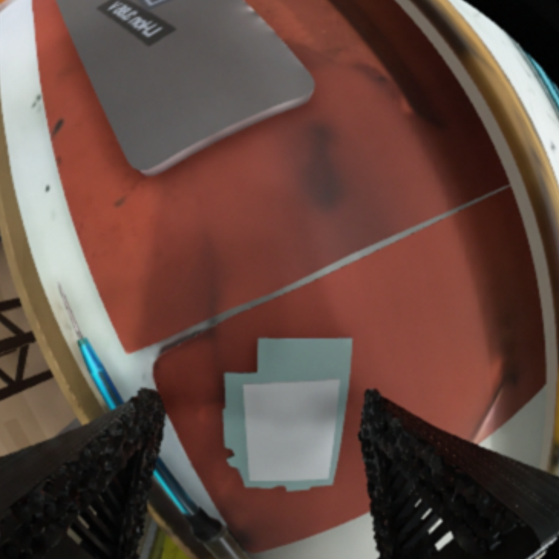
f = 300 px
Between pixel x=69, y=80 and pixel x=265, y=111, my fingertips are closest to pixel x=265, y=111.
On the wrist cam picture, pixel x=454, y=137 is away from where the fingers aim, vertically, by 101 mm up.
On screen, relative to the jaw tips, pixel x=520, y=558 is lower.
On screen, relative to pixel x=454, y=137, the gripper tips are lower.
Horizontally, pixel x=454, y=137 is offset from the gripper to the right.
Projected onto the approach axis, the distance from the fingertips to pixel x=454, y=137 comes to 44 mm.
